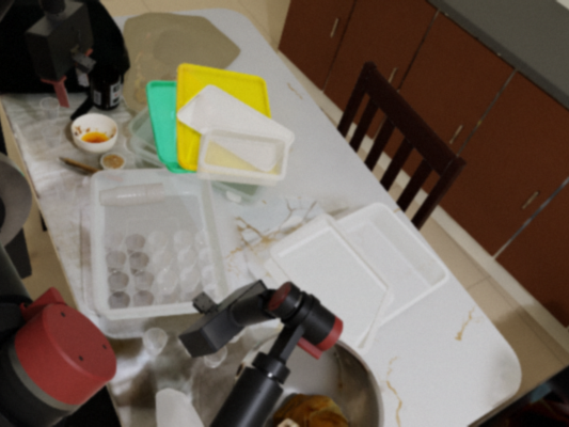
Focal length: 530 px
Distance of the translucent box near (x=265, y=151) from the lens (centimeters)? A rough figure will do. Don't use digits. one hundred twenty-five centimetres
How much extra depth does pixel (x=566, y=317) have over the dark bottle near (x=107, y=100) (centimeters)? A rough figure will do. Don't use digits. eighty-five centimetres
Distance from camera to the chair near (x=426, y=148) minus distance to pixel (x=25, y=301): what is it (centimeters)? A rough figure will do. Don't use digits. ninety-five centimetres
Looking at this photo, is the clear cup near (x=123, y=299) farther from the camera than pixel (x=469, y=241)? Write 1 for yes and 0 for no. 0
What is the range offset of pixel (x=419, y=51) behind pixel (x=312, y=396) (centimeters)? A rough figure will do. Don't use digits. one hundred twenty-nine centimetres
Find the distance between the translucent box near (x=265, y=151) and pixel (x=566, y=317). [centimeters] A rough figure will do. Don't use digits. one hundred sixty-two centimetres
